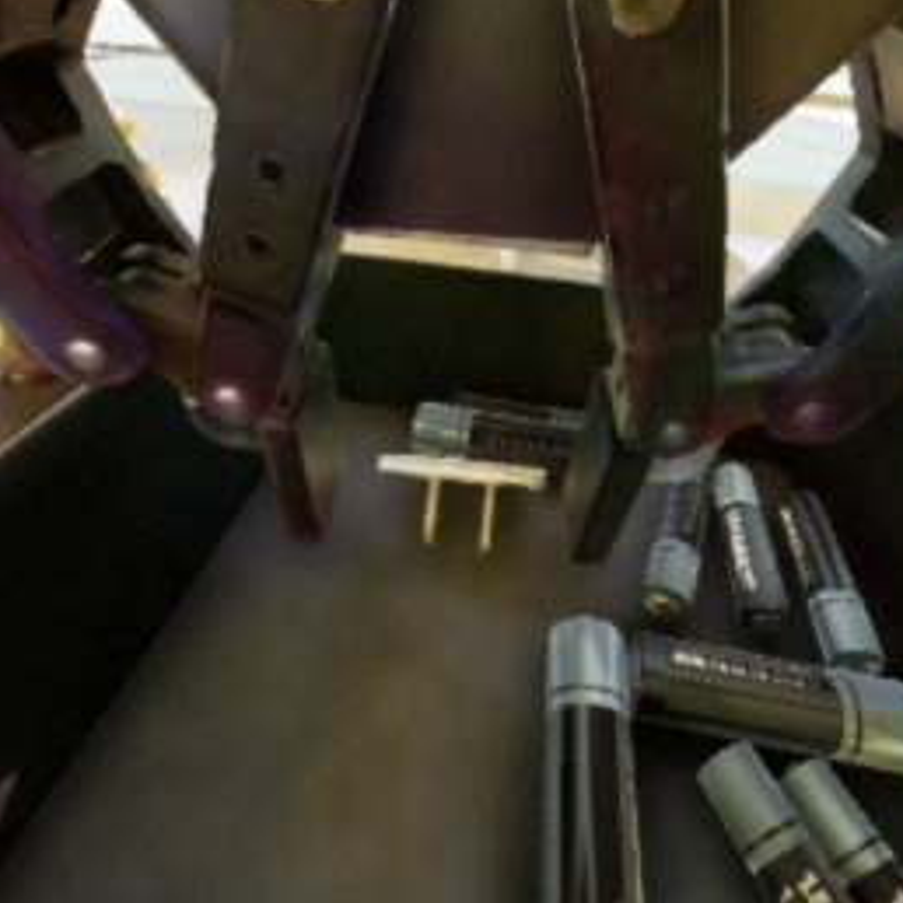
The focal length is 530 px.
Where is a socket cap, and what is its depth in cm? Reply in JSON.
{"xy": [481, 470], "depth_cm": 11.1}
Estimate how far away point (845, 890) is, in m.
0.077
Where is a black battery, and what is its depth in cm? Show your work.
Position in the image: (589, 841)
Endpoints: (542, 831), (637, 831)
Apparent span = 637 − 542 = 95 px
Actual span ≈ 1.3 cm
Distance = focal length × actual span / apparent span = 530 × 1.3 / 95 = 7.3 cm
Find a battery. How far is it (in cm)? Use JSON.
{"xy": [757, 568], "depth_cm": 11.7}
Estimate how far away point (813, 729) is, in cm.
9.0
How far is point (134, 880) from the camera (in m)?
0.077
